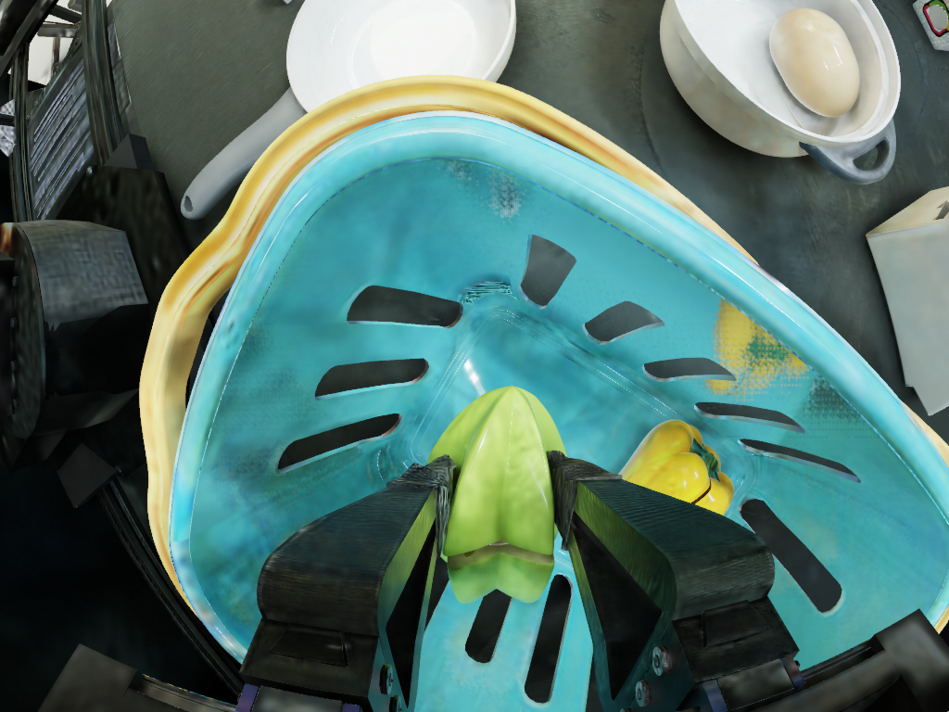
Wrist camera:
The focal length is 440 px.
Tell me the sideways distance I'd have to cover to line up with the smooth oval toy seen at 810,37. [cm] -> right: 14.1
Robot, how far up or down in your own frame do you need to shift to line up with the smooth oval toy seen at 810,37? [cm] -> up: 16.8
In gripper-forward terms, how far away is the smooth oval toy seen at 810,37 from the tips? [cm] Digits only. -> 5.0
